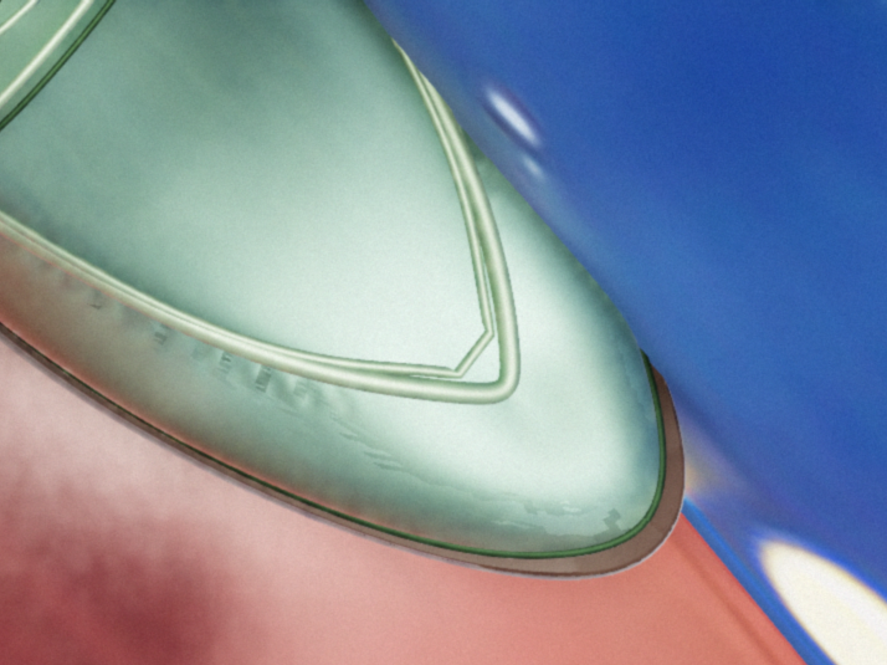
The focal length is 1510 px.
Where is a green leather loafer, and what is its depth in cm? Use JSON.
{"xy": [222, 235], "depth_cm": 23.9}
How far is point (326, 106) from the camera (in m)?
0.24
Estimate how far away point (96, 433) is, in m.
0.28
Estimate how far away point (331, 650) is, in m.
0.30
